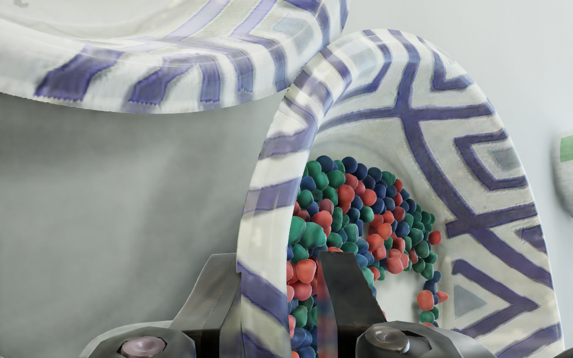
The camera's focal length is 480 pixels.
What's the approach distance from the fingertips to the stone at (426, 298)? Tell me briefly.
Close to 67 mm.
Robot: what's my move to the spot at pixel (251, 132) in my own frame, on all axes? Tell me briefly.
Should be 9 mm left, 33 mm up and 43 mm forward.
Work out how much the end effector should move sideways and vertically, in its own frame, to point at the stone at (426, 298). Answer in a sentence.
The sideways and vertical offset from the gripper's axis to the stone at (426, 298) is 51 mm right and 27 mm down.
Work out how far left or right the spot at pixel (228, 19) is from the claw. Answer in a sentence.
That's 13 mm left.
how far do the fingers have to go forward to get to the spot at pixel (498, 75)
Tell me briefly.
Estimated 178 mm.
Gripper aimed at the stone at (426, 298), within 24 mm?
no
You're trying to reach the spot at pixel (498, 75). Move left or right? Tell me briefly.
From what I can see, right.
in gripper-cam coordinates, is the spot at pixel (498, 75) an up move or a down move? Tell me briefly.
Up, toward the spot at pixel (498, 75).
